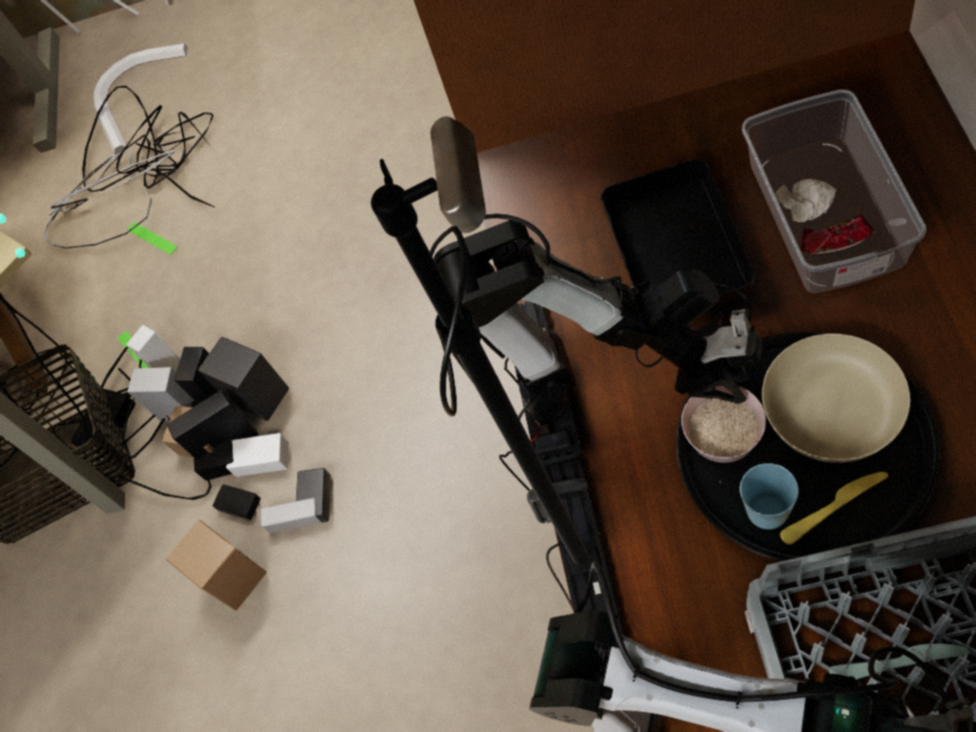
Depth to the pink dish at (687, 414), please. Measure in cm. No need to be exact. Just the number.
155
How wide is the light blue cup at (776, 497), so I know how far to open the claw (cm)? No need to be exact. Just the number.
8
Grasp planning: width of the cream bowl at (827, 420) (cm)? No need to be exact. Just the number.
20
